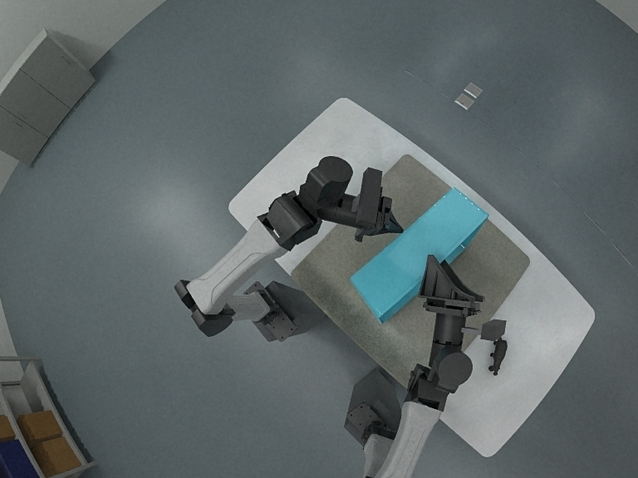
Prompt: which is deeper the dark toy animal at column 502, row 343 or the blue box at column 440, row 236
Reply in plain English.
Response: Probably the dark toy animal.

Prompt: The surface at column 404, row 232 vs the surface at column 256, row 466, which is nearer the lens? Reply in plain English.
Response: Going with the surface at column 404, row 232.

Prompt: How far back from the lens is the surface at column 450, row 56? Reply in plain English.
Response: I'd estimate 1785 millimeters.

Prompt: Estimate the camera's range to the surface at column 478, row 348. Reply in plain English.
Response: I'd say 723 millimeters.

Prompt: Distance of the surface at column 311, row 414 from the lens? Reply in plain English.
Response: Roughly 1401 millimeters.

Prompt: Need depth of the surface at column 134, row 264 from the camera. Reply in plain English.
Response: Roughly 1774 millimeters from the viewpoint.

